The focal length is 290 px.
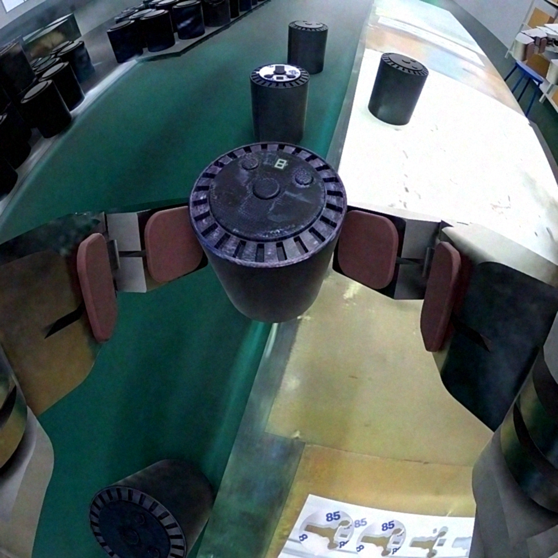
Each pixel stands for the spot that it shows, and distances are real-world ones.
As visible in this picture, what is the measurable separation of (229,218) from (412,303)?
18.4 centimetres

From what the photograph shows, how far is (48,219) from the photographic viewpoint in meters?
0.268

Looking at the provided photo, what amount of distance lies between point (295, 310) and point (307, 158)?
7.7cm

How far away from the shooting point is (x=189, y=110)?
1.105 ft

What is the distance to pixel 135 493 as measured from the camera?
4.18 inches

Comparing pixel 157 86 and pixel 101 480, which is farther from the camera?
pixel 157 86

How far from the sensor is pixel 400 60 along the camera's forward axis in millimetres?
247

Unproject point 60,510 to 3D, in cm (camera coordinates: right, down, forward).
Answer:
(-20.6, 21.7, 14.9)

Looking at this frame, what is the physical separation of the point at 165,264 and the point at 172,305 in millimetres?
131

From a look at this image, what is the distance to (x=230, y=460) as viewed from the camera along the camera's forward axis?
6.92 inches

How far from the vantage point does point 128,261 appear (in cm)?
10.3

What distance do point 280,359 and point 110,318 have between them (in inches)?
5.81

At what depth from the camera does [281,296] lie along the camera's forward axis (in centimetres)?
12.2

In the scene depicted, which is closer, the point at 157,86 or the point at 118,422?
the point at 118,422

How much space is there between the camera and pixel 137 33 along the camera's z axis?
0.368m

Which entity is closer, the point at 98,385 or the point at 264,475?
the point at 264,475

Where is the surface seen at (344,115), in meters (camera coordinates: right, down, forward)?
(0.083, -0.207, 0.318)
